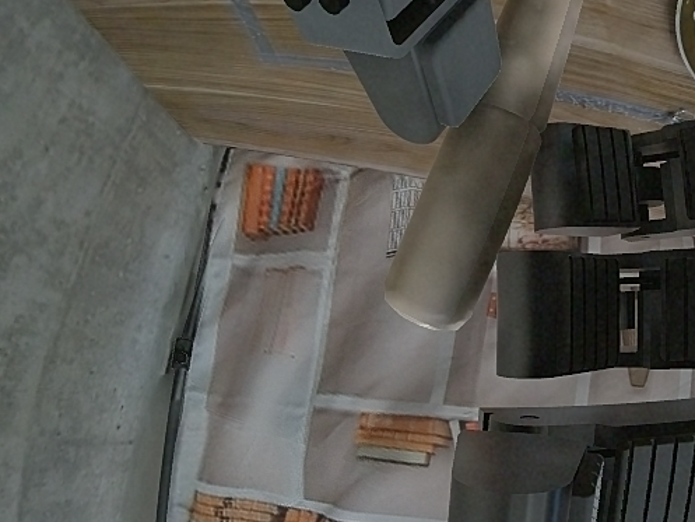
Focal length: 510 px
How far from the camera would you say point (610,339) is?
about 86 millimeters
Could you estimate how far point (105,521) is from the camera?
about 726 millimeters
closest to cam between point (127,406) and point (199,235)?
point (127,406)
